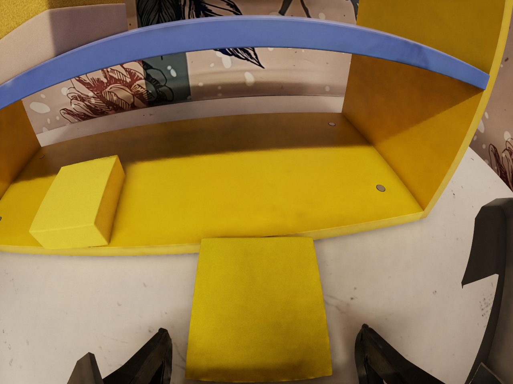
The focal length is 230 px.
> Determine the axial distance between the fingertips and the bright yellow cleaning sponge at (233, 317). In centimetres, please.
Still 1.3 centimetres.
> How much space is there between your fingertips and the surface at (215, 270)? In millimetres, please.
About 49 millimetres.
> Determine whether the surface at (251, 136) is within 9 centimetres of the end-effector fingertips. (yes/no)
No
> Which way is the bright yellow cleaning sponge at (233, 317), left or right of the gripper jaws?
Hmm, left.
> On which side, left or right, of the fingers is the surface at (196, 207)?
Left, no doubt.
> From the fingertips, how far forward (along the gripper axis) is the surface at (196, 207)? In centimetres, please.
10.2 centimetres along the approach axis.
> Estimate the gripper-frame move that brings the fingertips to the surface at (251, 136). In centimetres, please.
Shift 0.9 centimetres left, 6.6 centimetres up and 20.2 centimetres forward.
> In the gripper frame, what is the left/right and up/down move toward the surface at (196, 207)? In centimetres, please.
To center the surface at (196, 207) on the tool axis, the gripper moves 5.1 centimetres left and 2.5 centimetres up.
